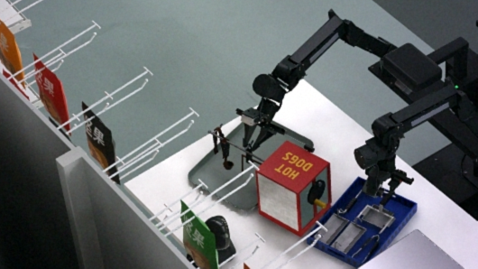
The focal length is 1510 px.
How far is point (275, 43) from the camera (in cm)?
616.3
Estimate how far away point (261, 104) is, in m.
4.484
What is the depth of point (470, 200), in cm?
509.8
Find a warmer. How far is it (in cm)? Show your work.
Pixel: (295, 190)
Opposite edges: (257, 191), (325, 160)
Apparent span = √((325 - 257)² + (191 - 160)²) = 75 px
Actual span ≈ 22.3 cm
Distance from the camera = focal length · actual span / apparent span = 1510 · 22.3 / 75 = 449.0 cm
